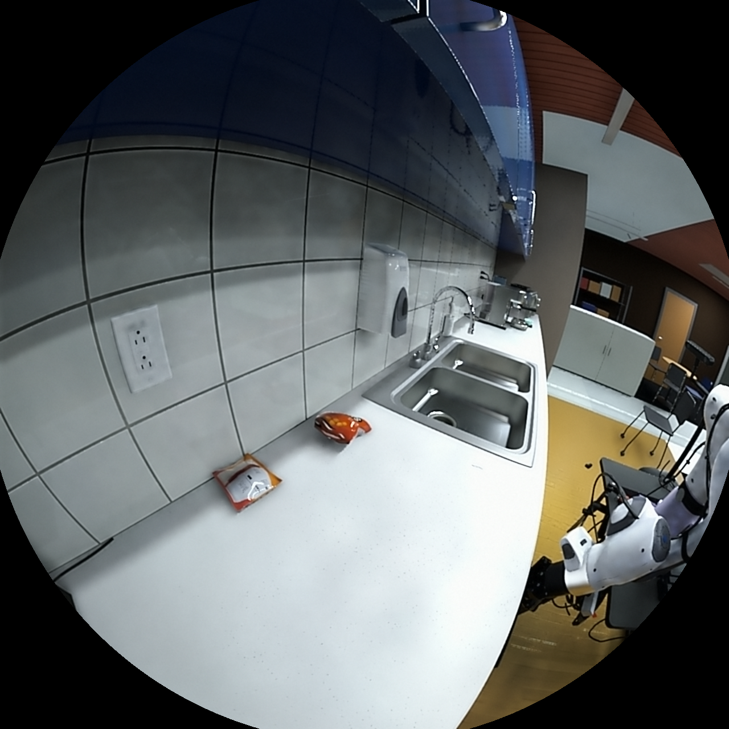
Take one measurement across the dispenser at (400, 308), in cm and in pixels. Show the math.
Physical span ≈ 14.0 cm
Opposite edges: (398, 337), (403, 287)
Span in the image = sqrt((403 - 398)^2 + (337 - 287)^2) = 50 px
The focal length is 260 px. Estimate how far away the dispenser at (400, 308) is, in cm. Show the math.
Distance = focal length * physical span / span in the image = 260 * 14.0 / 50 = 72.8 cm
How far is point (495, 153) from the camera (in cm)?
18.3
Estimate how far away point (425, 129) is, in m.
0.24
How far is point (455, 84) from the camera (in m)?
0.09
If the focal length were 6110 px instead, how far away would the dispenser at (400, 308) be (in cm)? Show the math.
Distance = focal length * physical span / span in the image = 6110 * 14.0 / 50 = 1710.8 cm
